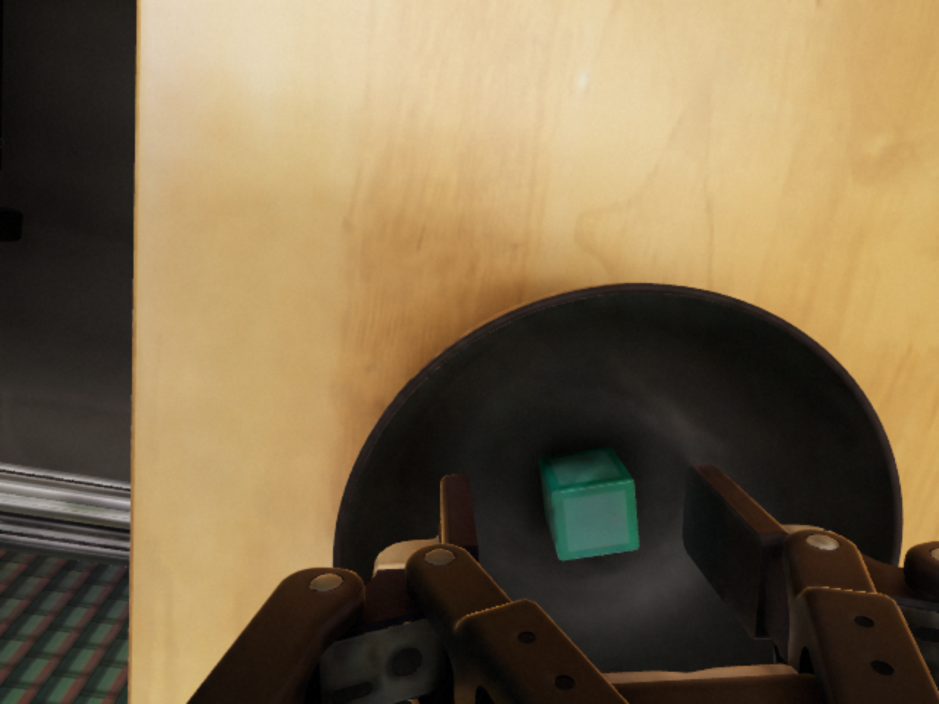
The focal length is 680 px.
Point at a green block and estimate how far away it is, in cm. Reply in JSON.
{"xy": [574, 512], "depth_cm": 23.2}
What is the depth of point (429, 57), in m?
0.228
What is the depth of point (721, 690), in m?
0.087
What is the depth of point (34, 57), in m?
0.884
